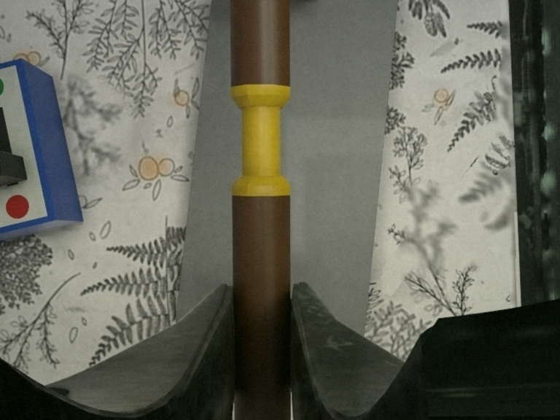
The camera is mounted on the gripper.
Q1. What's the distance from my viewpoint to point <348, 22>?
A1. 11.9 inches

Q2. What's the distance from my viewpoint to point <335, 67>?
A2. 11.9 inches

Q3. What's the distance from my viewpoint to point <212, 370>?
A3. 3.2 inches

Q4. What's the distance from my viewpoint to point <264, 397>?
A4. 4.6 inches

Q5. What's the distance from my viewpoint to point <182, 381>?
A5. 2.4 inches

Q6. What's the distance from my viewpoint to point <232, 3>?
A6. 4.5 inches

